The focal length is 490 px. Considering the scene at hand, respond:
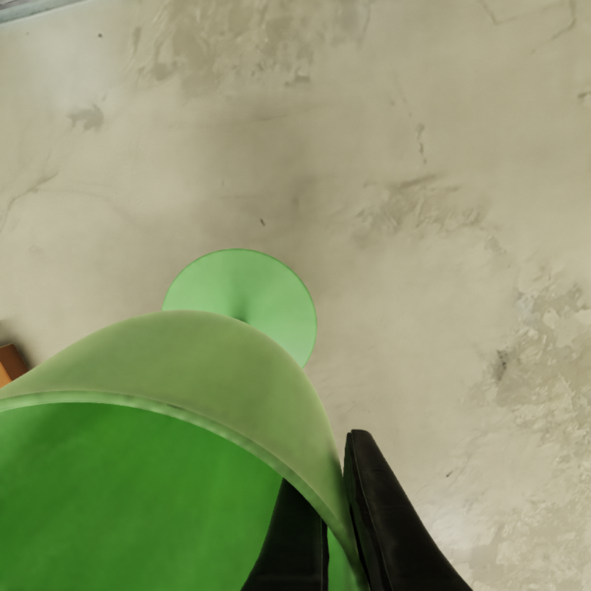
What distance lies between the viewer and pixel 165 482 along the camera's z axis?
154 mm

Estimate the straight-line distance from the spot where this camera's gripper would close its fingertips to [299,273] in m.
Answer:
0.22

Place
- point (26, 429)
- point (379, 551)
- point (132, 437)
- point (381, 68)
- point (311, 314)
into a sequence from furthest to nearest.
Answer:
point (381, 68)
point (311, 314)
point (132, 437)
point (26, 429)
point (379, 551)

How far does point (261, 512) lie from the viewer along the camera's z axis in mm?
144

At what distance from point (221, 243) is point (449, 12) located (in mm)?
199

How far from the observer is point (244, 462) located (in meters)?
0.16

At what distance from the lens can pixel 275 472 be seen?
150 mm

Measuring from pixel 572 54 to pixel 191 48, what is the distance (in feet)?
0.77

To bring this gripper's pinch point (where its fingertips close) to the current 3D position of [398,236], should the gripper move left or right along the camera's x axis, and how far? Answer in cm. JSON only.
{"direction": "right", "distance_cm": 5.9}

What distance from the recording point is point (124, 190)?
0.32m

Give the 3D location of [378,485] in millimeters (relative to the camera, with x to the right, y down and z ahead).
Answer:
(14, 31, 80)

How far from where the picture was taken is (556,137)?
0.989 feet

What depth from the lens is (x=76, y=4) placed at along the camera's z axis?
0.30 meters

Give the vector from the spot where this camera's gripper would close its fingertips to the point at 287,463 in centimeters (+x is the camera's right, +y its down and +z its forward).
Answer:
(-0.8, -1.0, -3.2)

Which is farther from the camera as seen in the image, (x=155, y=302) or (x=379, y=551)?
(x=155, y=302)

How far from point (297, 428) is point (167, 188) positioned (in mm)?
265

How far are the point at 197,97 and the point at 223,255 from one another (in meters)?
0.14

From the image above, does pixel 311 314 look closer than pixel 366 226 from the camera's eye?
Yes

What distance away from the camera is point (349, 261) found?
1.037 ft

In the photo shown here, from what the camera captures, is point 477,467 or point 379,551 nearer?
point 379,551

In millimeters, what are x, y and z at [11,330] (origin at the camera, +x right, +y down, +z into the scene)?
(-194, 24, 332)

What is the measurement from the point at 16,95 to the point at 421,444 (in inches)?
13.80

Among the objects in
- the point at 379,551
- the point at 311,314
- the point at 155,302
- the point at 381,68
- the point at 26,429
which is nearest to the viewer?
the point at 379,551

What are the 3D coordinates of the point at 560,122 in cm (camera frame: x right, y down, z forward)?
(16.4, -10.7, 30.0)

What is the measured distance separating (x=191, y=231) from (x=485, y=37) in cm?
21.8

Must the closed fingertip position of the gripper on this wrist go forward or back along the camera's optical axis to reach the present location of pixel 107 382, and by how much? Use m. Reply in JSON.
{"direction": "back", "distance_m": 0.031}

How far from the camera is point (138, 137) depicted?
313 millimetres
